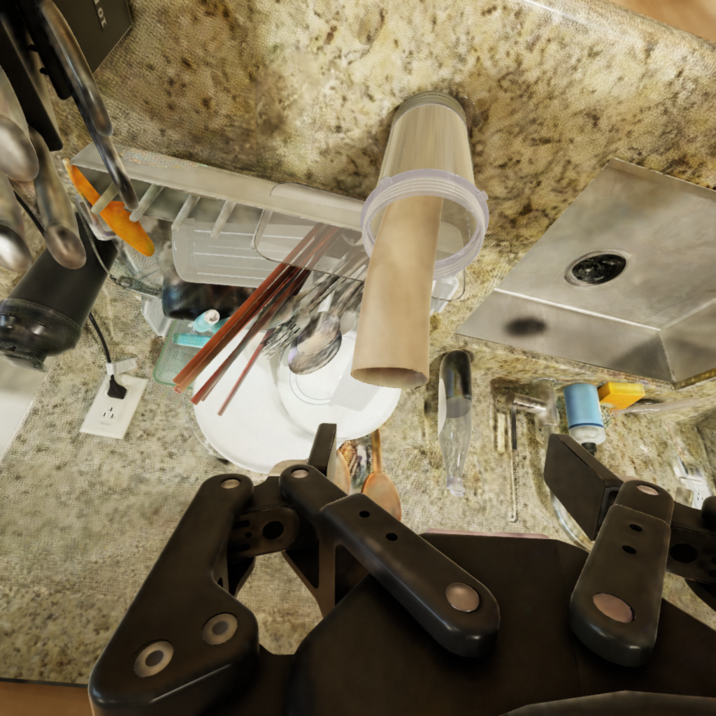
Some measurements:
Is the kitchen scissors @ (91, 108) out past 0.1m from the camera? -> yes
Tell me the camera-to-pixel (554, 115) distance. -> 0.355m
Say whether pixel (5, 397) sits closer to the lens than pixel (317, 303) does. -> no
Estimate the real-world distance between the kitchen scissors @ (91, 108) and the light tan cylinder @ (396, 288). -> 0.197m
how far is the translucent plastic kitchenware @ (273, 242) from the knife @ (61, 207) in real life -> 0.169m
